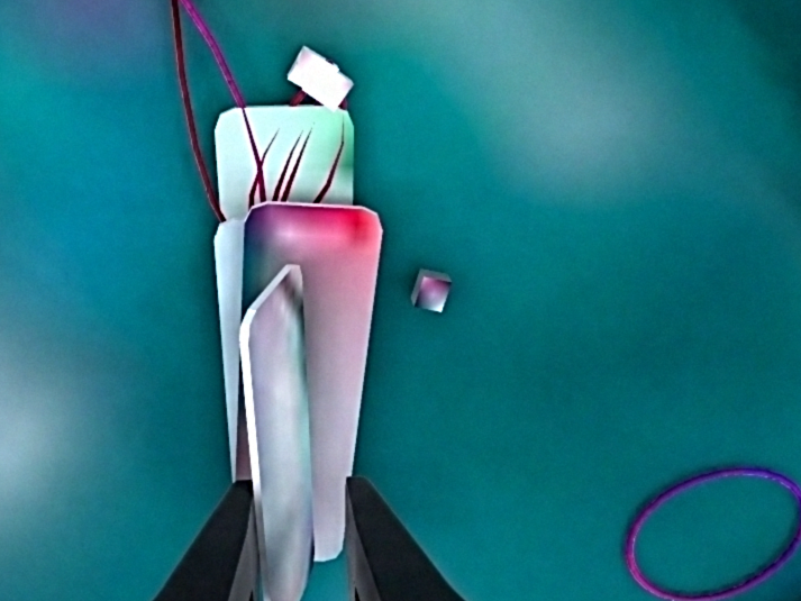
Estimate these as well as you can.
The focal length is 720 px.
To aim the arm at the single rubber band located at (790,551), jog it 9.4 cm to the right and 3.0 cm down.
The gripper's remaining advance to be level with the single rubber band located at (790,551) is 1.9 cm.
